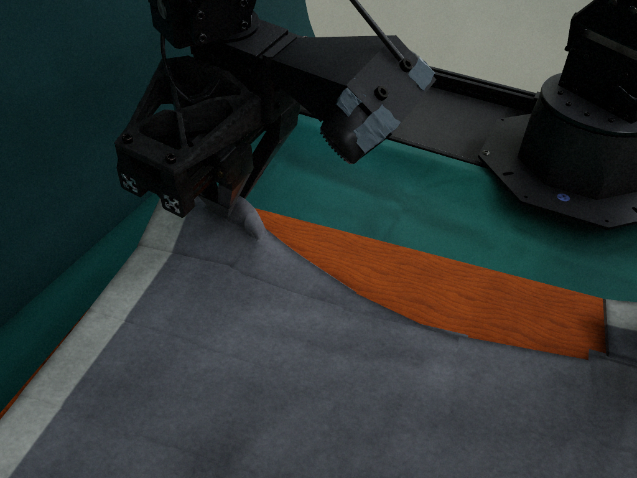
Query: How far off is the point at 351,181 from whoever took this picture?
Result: 27.1 in
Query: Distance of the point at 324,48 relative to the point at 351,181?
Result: 14.4 in
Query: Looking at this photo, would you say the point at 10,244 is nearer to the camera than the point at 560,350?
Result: No
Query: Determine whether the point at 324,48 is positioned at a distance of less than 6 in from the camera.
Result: No
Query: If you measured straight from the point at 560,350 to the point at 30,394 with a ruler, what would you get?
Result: 13.0 in
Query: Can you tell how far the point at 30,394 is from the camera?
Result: 14.4 in
